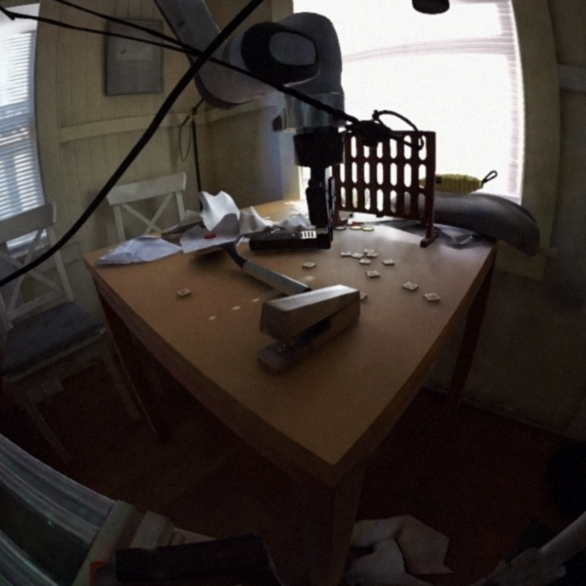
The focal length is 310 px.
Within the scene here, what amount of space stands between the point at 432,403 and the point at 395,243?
0.823m

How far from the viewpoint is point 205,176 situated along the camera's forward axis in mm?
1734

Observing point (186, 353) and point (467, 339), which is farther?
point (467, 339)

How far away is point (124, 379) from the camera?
1.372 meters

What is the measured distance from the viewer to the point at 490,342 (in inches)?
37.71

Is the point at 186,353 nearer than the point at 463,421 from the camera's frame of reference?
Yes

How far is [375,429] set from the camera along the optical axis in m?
0.235

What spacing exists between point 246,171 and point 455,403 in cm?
146.8

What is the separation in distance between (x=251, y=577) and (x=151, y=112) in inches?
72.10

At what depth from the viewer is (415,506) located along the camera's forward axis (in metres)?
0.735

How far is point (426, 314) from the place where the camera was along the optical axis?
363mm

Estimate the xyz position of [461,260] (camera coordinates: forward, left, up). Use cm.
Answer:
(52.4, -32.0, 6.0)

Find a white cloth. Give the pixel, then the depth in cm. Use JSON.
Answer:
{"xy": [226, 234], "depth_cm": 78.7}

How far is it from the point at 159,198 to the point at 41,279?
0.792 metres

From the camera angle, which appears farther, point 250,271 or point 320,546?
point 250,271

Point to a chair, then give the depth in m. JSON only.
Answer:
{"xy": [68, 359], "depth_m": 0.841}

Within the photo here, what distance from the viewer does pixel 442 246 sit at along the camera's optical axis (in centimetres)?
60.2

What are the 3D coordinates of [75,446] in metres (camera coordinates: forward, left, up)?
(0.954, 0.911, -0.648)

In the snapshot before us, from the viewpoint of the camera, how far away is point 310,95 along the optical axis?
34.4 centimetres
